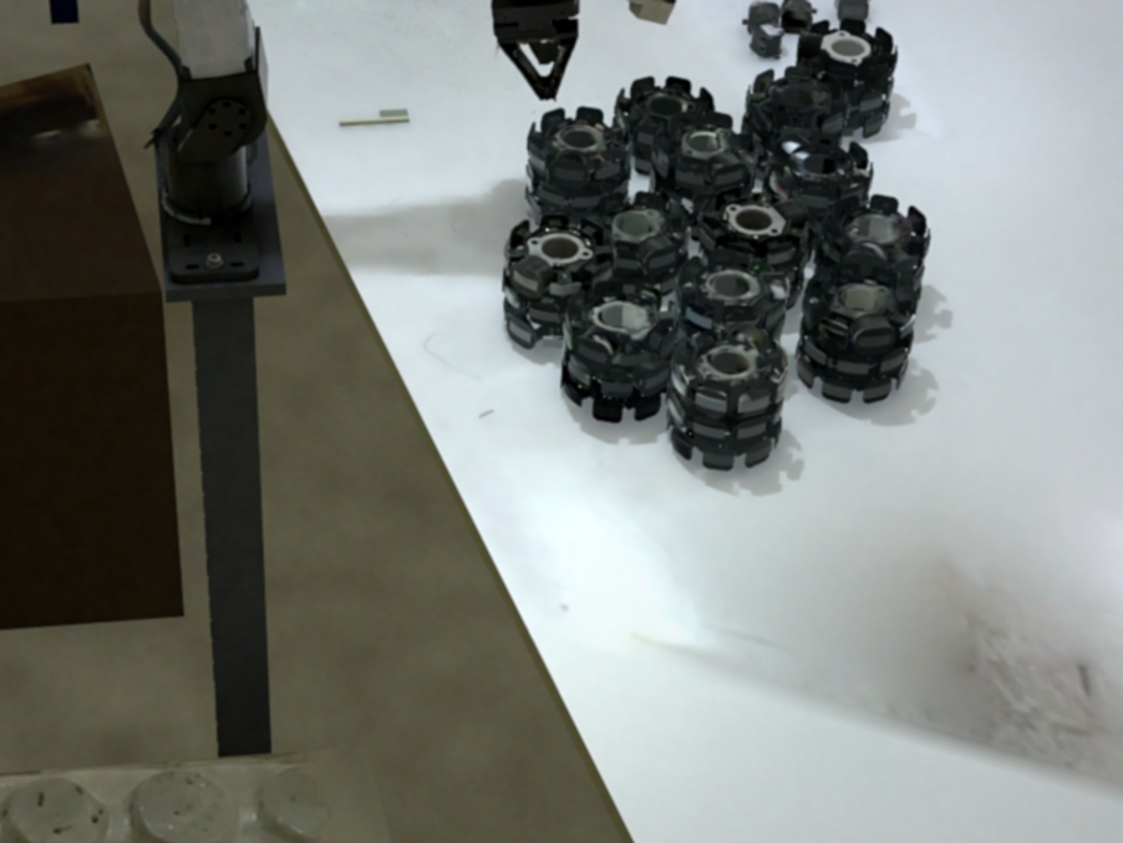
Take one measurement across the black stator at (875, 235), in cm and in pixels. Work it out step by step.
Physical size ≈ 8.6 cm
Edge pixels: (819, 235), (930, 235)
Size in pixels = 930 − 819 = 111 px
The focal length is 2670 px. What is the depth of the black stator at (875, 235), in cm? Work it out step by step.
Depth = focal length × physical size ÷ size in pixels = 2670 × 8.6 ÷ 111 = 206.9 cm
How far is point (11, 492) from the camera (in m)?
2.787
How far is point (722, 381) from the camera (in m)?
1.923
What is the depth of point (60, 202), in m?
2.749
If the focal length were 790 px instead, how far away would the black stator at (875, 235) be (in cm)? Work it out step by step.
Depth = focal length × physical size ÷ size in pixels = 790 × 8.6 ÷ 111 = 61.2 cm
